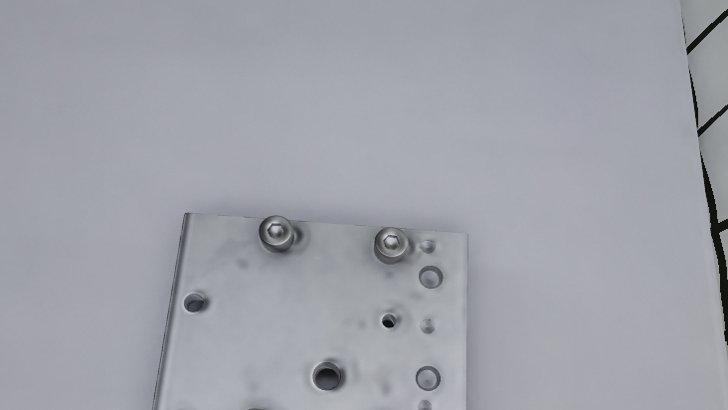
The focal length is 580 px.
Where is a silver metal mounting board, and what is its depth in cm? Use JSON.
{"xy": [273, 337], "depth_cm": 22.3}
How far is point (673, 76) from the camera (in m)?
0.311
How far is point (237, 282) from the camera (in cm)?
22.9
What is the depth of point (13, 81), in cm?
29.1
